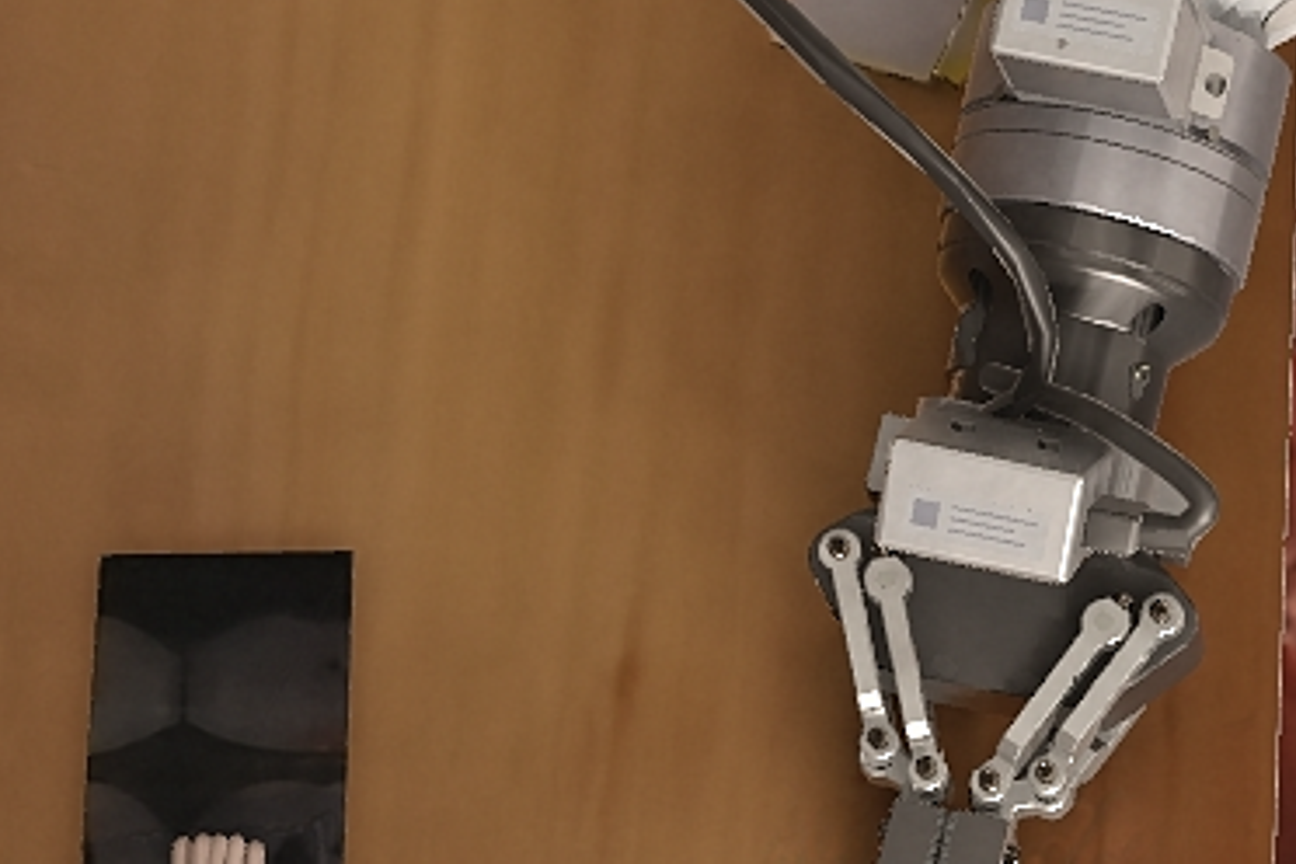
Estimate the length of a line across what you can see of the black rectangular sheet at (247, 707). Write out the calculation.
True span ~ 6.1 cm
Opposite edges: (90, 703), (348, 711)
Apparent span = sqrt((348 - 90)**2 + (711 - 703)**2) = 258 px
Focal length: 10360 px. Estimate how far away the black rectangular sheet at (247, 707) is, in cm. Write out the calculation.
Depth = focal length * true span / apparent span = 10360 * 6.1 / 258 = 244.9 cm
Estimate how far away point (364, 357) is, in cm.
250.8
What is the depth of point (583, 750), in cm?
244.3
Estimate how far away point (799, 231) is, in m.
2.53
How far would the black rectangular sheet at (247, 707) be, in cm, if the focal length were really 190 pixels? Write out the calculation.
Depth = focal length * true span / apparent span = 190 * 6.1 / 258 = 4.5 cm
